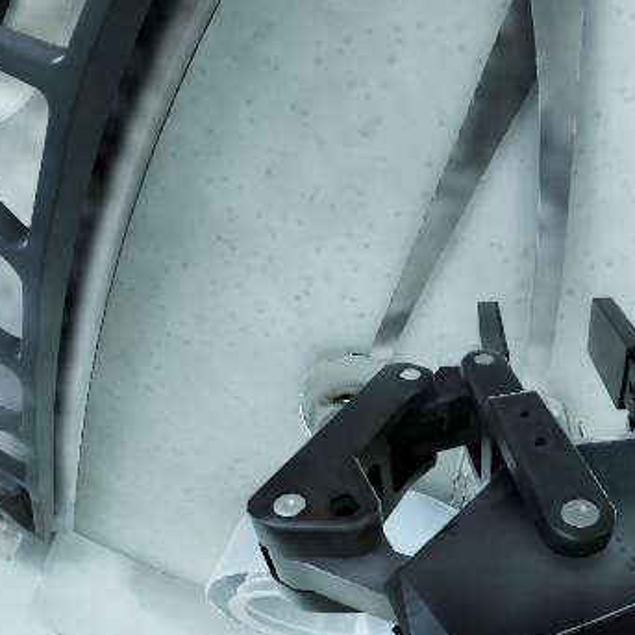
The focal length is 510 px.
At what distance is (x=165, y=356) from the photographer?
238 millimetres

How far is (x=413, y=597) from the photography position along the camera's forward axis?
0.067 metres

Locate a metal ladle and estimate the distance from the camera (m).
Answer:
(454, 189), 0.156 m

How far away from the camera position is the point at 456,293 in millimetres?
185

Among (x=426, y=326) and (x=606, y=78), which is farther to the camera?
(x=426, y=326)

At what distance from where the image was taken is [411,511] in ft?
0.799

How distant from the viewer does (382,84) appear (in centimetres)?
14.1

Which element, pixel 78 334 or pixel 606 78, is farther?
pixel 78 334

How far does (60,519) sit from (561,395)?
40.7 cm

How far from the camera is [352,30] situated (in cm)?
13.3

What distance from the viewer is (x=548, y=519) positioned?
0.066 metres

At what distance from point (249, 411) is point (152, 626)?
0.320 m

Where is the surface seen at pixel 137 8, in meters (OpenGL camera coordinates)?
(-0.052, 0.077, -0.112)

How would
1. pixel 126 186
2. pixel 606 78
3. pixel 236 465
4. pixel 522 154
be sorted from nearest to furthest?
pixel 606 78
pixel 522 154
pixel 126 186
pixel 236 465

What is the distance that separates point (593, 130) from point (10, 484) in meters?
0.470

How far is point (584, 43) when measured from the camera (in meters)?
0.119

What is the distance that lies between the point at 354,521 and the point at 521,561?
27mm

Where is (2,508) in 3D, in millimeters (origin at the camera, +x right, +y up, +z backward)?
(-249, -147, -328)
